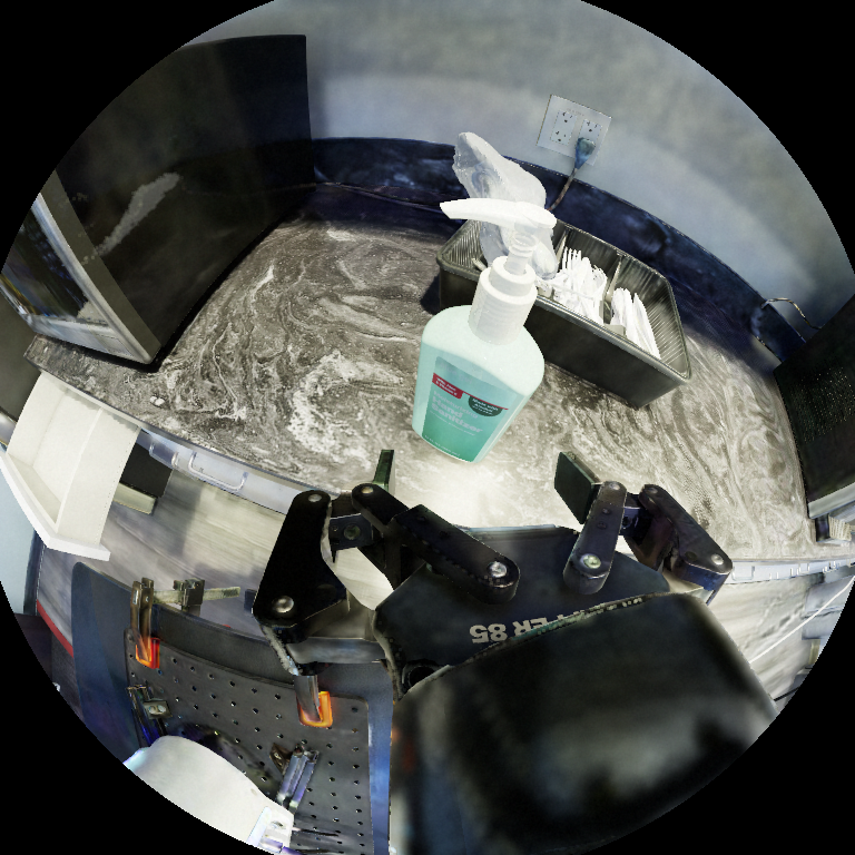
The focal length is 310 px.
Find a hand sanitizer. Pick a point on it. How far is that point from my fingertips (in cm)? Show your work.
Where the fingertips would meet: pixel (474, 457), depth ≈ 16.9 cm
Hand sanitizer: pixel (478, 375), depth ≈ 15.7 cm
Forward = object depth − fingertip depth = 15.7 − 16.9 = -1.2 cm
Right of the fingertips ≈ 0.0 cm
Down from the fingertips ≈ -4.3 cm
Straight-line distance = √(forward² + right² + down²) = √((-1.2)² + 0.0² + (-4.3)²) = 4.5 cm
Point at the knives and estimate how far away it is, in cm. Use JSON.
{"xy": [641, 314], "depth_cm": 34.3}
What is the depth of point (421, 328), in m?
0.331
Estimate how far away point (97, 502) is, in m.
0.319
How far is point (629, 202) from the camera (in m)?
0.407
